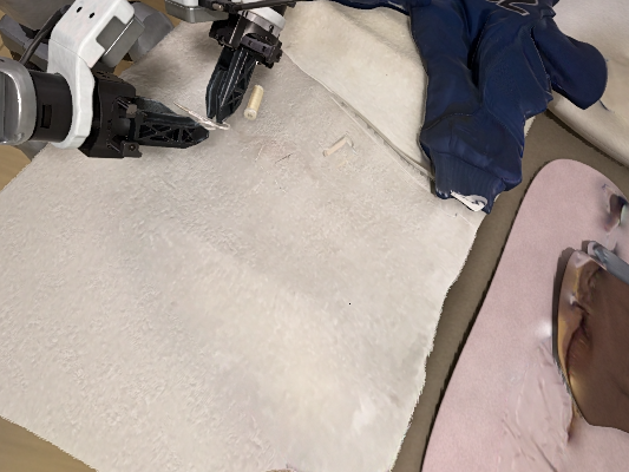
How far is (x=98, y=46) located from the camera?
0.296m

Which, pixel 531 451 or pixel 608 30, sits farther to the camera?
pixel 608 30

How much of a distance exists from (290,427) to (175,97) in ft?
1.462

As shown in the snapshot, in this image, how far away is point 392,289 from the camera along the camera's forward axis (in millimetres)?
556

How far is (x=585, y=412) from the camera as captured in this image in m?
0.794

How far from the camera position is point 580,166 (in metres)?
1.039

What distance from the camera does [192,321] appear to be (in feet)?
1.493

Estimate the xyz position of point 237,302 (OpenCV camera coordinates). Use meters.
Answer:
(-0.088, 0.077, 0.482)

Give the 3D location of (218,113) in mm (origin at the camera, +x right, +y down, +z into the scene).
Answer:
(-98, -126, 432)

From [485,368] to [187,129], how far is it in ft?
2.334

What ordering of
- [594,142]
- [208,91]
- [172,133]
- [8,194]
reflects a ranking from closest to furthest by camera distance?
[172,133] → [208,91] → [8,194] → [594,142]

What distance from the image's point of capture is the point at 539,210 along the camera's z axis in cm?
97.7

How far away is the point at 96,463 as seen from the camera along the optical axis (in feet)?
1.239

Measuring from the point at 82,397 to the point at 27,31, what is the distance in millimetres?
489

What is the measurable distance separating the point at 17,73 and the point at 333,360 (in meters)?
0.384

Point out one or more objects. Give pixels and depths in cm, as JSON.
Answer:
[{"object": "pale yellow thread spool", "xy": [257, 93], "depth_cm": 60.9}, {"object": "blue sweatpants", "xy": [465, 60], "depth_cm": 73.9}, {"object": "brown garment", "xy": [589, 314], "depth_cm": 86.8}, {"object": "small grey-blue slab", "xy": [610, 259], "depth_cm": 93.6}]

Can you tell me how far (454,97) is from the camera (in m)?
0.684

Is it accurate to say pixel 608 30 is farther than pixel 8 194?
Yes
